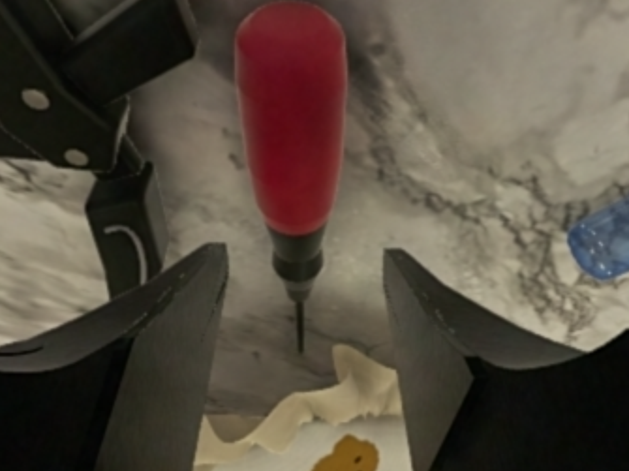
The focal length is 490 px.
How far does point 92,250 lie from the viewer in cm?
18.5

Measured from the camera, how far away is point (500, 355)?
71 mm

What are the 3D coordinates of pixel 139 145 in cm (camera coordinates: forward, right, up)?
(14.3, -5.0, 2.7)

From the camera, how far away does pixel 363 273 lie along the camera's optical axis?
197 millimetres

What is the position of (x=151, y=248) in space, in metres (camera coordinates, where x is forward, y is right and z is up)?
(0.154, -0.049, -0.003)

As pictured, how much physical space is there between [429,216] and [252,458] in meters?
0.140

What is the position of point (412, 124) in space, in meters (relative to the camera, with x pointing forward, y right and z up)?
(0.135, 0.028, 0.032)

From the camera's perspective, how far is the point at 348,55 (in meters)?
0.117

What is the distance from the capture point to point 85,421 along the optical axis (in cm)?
7.4

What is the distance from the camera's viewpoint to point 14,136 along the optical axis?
12.0cm

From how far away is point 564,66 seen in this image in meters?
0.119

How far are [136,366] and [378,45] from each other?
0.087 m

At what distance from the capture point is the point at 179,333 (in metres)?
0.108

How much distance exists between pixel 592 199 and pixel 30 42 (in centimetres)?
16.5

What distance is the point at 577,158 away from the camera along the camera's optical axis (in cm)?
14.5
